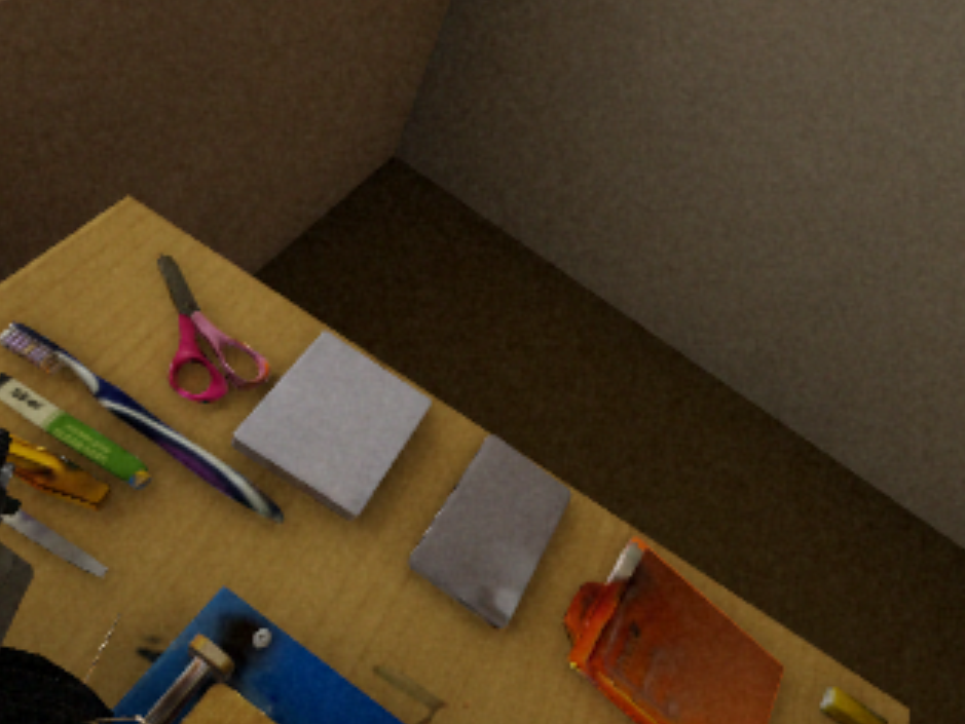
**Question:** how wide the white square box is? (in cm) No need to be exact.
**Answer:** roughly 9 centimeters

**Question:** Please give distance of the white square box seen at 300,432 from the pink scissors seen at 192,349. (in cm) No need to be exact.
**Answer:** roughly 9 centimeters

**Question:** Could you estimate how far the pink scissors is from the camera? (in cm) No need to be exact.
**Answer:** roughly 46 centimeters

